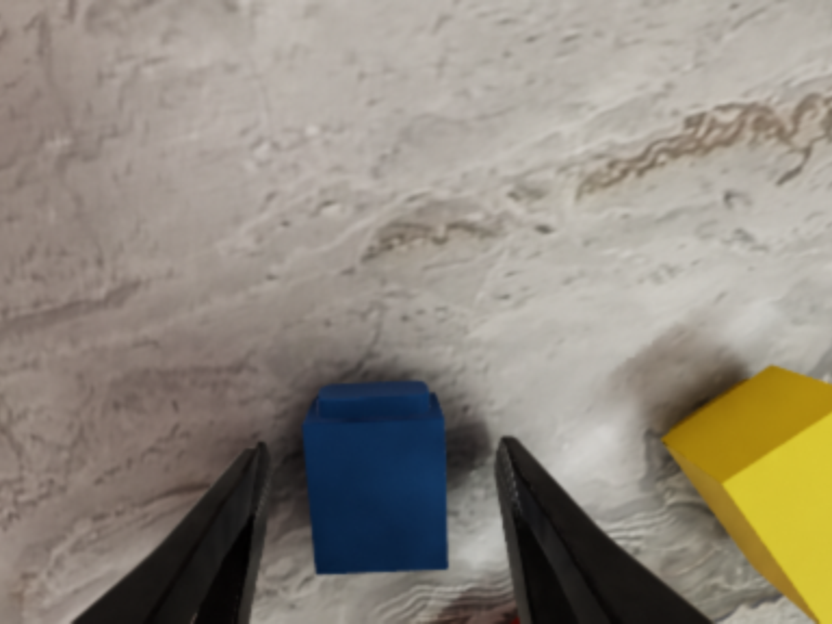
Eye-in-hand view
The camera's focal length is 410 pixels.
Q: To get my fingers lined up with the spot at (633, 393), which way and how far do I move sideways in cm?
A: right: 6.7
Q: Operator check: the spot at (538, 70) left or right of TCP?
A: right
Q: Left or right: where is the spot at (765, 9) relative to the jaws?
A: right
Q: How far must the jaws travel forward to reach the level of the spot at (633, 393) in cm? Number only.
A: 1.1
Q: How far in front of the end effector tip, along its axis, is the spot at (765, 9) in cm? Number only.
A: 4.6
Q: What's the camera depth reading for the spot at (538, 70) in cm? Number only.
A: 9.3
